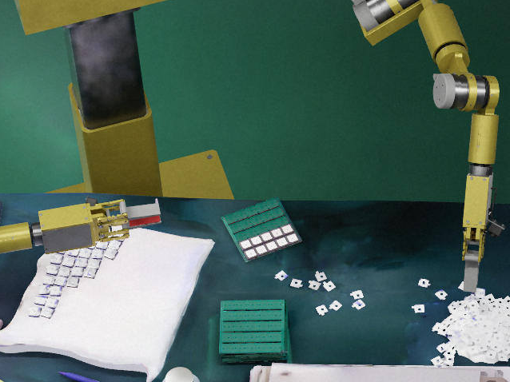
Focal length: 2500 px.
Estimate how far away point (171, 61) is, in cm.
607.8
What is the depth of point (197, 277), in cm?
466.6
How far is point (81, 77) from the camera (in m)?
4.76
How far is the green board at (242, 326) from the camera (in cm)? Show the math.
True size ≈ 11.8 cm
Endpoints: (220, 326), (284, 326)
Size in pixels = 284 - 220 = 64 px
Depth = focal length * true size / size in pixels = 2500 * 11.8 / 64 = 460.9 cm
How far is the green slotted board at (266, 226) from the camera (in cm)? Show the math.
True size ≈ 11.7 cm
Endpoints: (233, 239), (290, 218)
Size in pixels = sqrt((290 - 233)^2 + (239 - 218)^2) = 61 px
Depth = focal length * true size / size in pixels = 2500 * 11.7 / 61 = 479.5 cm
